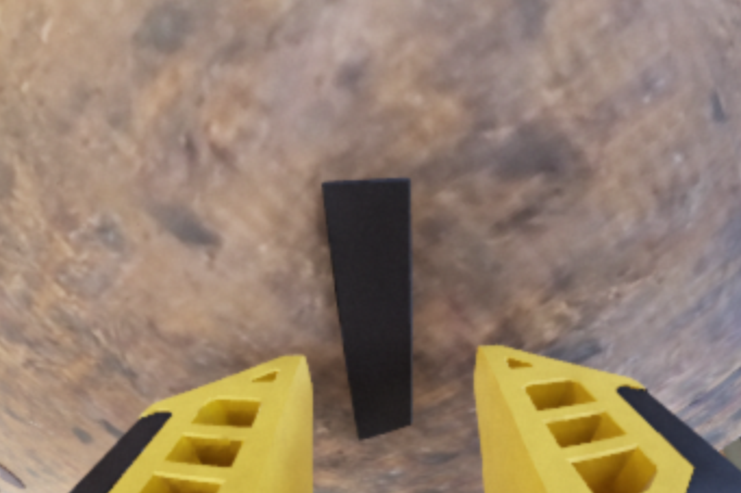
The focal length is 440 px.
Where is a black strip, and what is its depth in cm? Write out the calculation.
Location: (359, 279)
Opposite edges: (336, 310), (412, 307)
Size in the image = √((412 - 336)² + (310 - 307)²) = 76 px
Actual size ≈ 1.6 cm
Depth = focal length · actual size / size in the image = 440 · 1.6 / 76 = 9.3 cm
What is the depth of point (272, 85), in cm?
7.2
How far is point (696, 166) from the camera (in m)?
0.080
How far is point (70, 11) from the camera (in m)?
0.062
